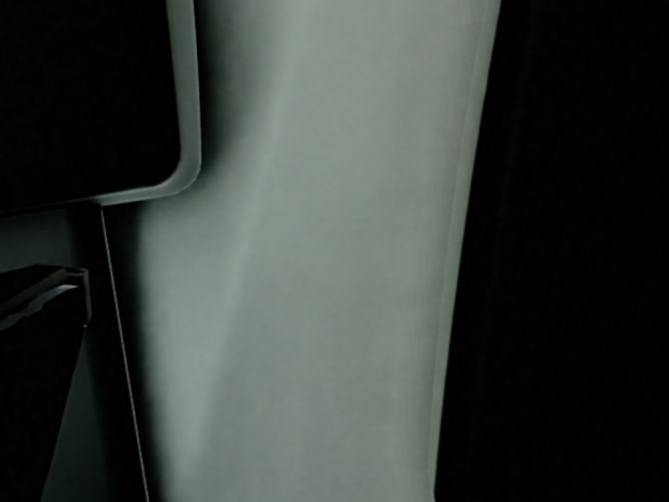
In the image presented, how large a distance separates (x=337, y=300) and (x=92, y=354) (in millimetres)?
30

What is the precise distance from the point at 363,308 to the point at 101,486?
0.038 metres

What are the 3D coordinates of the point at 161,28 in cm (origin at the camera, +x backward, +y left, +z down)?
(-12.6, 1.8, -2.3)

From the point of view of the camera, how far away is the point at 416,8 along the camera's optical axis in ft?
0.495

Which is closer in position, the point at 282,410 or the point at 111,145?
the point at 111,145

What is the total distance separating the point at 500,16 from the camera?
0.395 ft

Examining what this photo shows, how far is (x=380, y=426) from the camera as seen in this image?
0.486 ft

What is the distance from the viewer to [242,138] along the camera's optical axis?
0.495 ft

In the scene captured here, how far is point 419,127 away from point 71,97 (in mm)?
45

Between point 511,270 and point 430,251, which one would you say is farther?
point 430,251

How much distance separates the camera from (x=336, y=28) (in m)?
0.151

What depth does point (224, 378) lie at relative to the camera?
14.9 cm

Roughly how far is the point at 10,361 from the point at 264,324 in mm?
62

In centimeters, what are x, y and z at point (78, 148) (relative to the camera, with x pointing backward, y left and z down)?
(-12.6, 2.6, -1.1)

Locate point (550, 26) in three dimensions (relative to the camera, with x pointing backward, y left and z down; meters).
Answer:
(-0.117, -0.021, -0.022)

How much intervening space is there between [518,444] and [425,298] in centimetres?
3.2

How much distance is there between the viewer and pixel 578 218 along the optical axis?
11.8 cm

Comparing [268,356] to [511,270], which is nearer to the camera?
[511,270]

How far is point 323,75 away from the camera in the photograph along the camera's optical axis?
15.1 centimetres

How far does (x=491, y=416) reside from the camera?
12.1 cm
